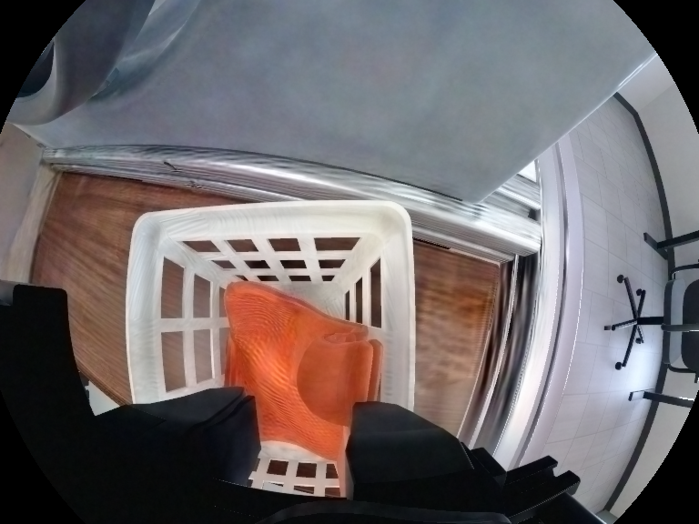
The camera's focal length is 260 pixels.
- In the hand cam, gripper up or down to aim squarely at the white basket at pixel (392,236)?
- up
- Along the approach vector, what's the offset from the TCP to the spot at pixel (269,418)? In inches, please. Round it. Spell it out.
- two inches
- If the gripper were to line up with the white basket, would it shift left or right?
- right
